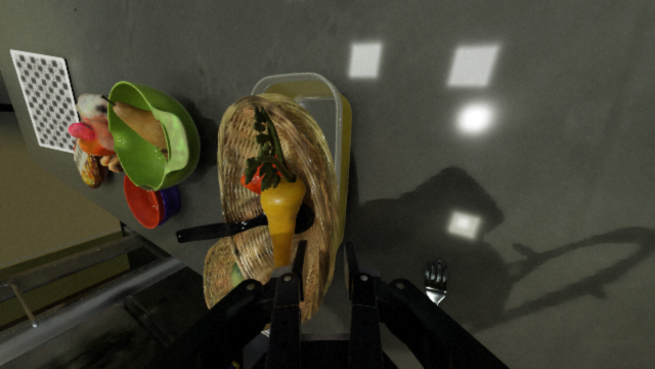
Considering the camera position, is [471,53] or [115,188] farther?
[115,188]

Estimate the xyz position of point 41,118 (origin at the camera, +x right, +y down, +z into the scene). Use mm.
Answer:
(-975, -225, 697)

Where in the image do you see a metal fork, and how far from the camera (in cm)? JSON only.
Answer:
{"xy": [436, 289], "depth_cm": 25.9}

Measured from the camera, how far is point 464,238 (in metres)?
0.233

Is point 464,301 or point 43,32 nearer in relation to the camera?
point 464,301

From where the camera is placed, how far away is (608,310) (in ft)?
0.625

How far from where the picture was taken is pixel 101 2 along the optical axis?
0.463 m

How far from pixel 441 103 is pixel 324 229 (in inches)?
7.20

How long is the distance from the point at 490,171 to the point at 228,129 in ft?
0.876

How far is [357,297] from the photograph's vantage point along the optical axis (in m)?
0.101

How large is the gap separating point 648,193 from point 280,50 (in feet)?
1.293

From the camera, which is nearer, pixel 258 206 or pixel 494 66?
pixel 494 66

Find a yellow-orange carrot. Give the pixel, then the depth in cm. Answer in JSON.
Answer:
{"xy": [279, 205], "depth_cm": 17.3}

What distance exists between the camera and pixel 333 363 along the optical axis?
0.247 feet

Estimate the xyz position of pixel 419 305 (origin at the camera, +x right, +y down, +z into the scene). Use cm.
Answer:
(4.3, 5.7, 9.6)

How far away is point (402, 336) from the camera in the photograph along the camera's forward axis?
10.5 centimetres

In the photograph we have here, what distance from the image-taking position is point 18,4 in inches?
27.56

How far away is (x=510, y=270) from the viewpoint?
219mm

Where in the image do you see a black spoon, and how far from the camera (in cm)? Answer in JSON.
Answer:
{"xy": [183, 234], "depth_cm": 28.9}

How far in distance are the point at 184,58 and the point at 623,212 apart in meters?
0.610
